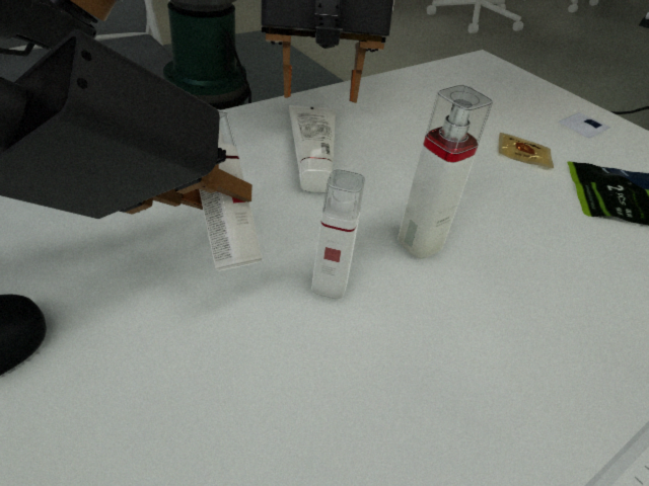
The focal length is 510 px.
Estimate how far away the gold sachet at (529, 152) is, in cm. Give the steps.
Physical span ≈ 7.1 cm
Endpoints: (498, 143), (552, 160)
Apparent span = √((552 − 498)² + (160 − 143)²) = 57 px
Depth = focal length × physical span / apparent span = 510 × 7.1 / 57 = 63.5 cm
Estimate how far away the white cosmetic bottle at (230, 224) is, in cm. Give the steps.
Physical span ≈ 3.5 cm
Endpoints: (207, 230), (253, 220)
Apparent span = √((253 − 207)² + (230 − 220)²) = 47 px
Depth = focal length × physical span / apparent span = 510 × 3.5 / 47 = 38.0 cm
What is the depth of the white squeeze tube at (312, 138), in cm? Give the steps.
Physical span ≈ 4.8 cm
Endpoints: (294, 138), (334, 138)
Apparent span = 334 − 294 = 40 px
Depth = focal length × physical span / apparent span = 510 × 4.8 / 40 = 61.2 cm
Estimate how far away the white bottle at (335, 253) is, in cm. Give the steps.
Physical span ≈ 2.9 cm
Endpoints: (316, 250), (351, 256)
Apparent span = √((351 − 316)² + (256 − 250)²) = 36 px
Depth = focal length × physical span / apparent span = 510 × 2.9 / 36 = 41.1 cm
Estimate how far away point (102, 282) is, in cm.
43.7
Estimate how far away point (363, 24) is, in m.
0.546
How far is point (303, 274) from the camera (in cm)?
46.8
